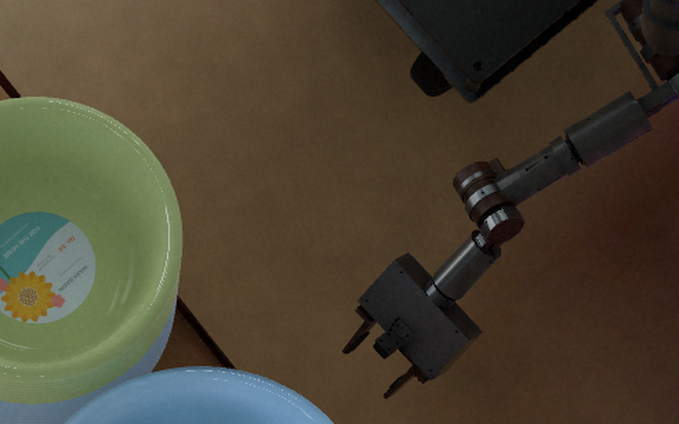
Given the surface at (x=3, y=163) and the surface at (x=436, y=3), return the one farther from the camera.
the surface at (x=436, y=3)
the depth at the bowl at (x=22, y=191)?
4.55 meters
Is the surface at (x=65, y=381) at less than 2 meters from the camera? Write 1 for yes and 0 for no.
0
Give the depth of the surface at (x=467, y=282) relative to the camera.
4.84 meters
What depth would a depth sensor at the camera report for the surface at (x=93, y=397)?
4.46 meters
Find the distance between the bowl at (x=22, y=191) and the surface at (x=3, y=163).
0.04 meters
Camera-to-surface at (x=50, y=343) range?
4.49 meters
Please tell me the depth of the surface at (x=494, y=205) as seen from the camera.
4.80 meters
